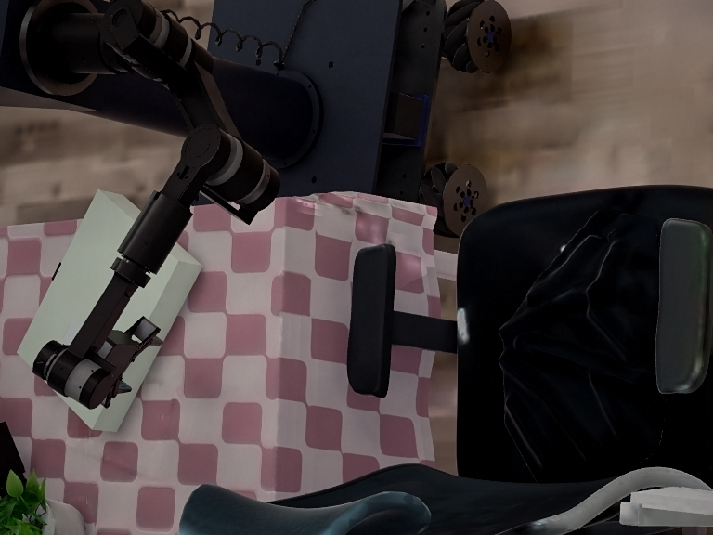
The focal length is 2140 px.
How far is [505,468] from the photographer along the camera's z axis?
11.156 ft

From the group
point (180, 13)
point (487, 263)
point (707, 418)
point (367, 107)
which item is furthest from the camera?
point (180, 13)

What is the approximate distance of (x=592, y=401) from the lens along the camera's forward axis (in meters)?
3.280

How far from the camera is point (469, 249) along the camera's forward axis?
3.507 m

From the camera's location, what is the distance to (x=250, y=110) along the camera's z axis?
12.719 ft

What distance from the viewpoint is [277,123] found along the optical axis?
393.7 cm

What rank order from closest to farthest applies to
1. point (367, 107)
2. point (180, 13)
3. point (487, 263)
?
point (487, 263), point (367, 107), point (180, 13)

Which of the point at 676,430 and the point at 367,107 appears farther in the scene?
the point at 367,107

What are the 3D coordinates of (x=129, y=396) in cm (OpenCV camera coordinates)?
(-37.4, 21.2, 351.8)

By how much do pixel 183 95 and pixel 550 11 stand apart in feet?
3.413

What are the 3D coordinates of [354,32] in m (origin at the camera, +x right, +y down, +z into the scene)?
(-0.004, -0.437, 3.980)

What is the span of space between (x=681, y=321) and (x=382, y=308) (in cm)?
54.6

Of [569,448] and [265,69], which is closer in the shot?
[569,448]

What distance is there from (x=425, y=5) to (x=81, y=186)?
1125 mm

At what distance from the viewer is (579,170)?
12.972 feet

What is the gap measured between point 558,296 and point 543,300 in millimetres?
30

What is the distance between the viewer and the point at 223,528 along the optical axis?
279.6 centimetres

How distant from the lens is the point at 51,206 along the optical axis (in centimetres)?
488.3

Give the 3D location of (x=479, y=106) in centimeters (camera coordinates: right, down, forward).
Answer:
(23.7, -31.1, 412.4)

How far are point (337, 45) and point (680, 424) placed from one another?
45.54 inches

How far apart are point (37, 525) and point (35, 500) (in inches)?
1.63

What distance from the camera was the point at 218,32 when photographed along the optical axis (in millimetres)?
3888

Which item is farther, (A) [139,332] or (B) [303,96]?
(B) [303,96]
